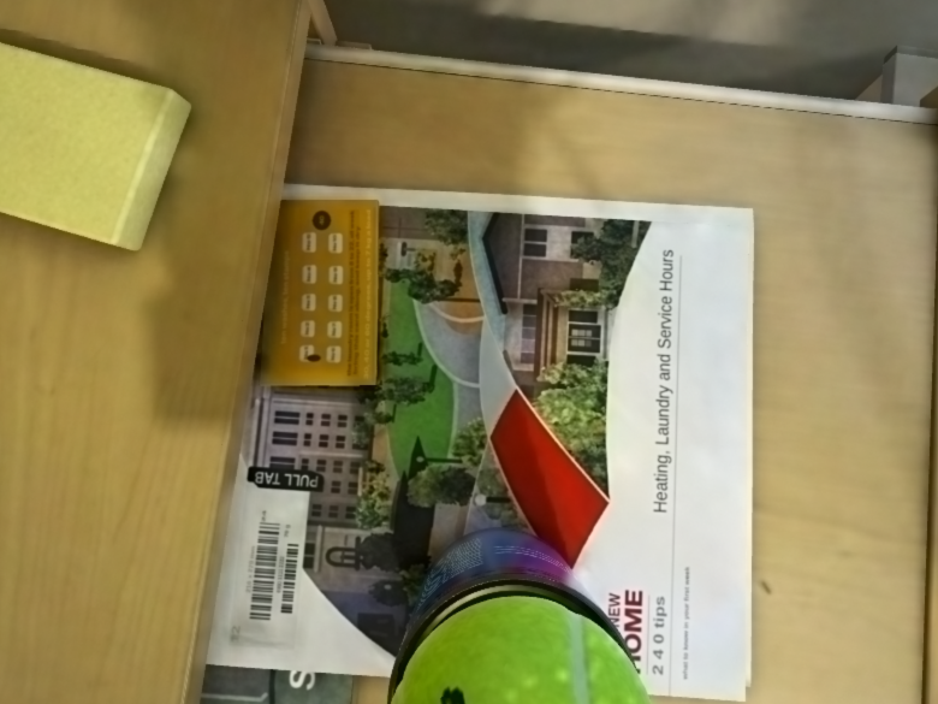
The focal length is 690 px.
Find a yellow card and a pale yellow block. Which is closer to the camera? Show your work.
Yellow card: at (316, 242), depth ~ 32.9 cm
Pale yellow block: at (46, 124), depth ~ 28.7 cm
Comparison: 28.7 < 32.9
Closer: pale yellow block
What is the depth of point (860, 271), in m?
0.334
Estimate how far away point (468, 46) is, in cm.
52.8
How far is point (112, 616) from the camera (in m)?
0.282
